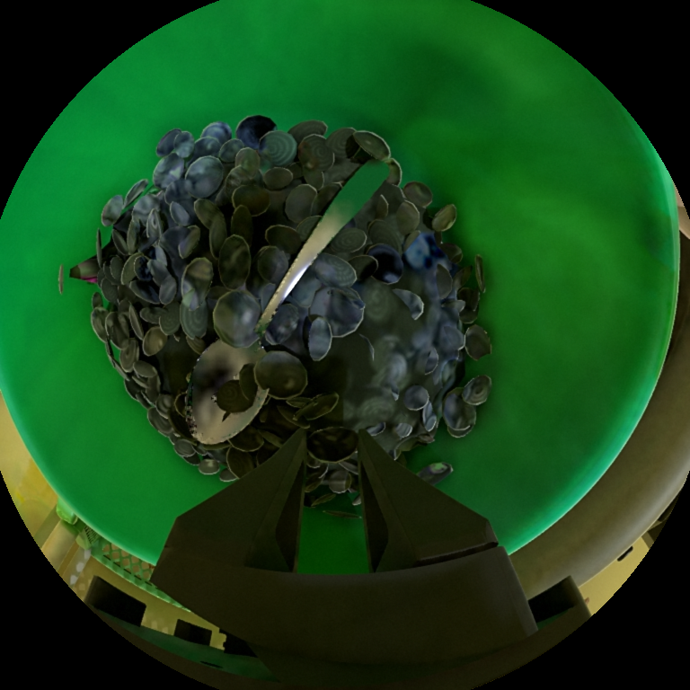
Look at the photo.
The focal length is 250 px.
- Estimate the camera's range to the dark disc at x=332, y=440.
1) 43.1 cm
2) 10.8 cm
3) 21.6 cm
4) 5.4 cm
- 2
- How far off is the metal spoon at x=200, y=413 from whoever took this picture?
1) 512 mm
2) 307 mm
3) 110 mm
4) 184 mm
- 3
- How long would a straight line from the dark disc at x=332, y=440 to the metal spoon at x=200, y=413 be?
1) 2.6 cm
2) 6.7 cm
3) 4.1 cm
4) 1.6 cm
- 2
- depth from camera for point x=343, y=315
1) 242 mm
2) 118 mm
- 2
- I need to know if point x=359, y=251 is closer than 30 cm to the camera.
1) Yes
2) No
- 1
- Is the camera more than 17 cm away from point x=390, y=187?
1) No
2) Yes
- 1
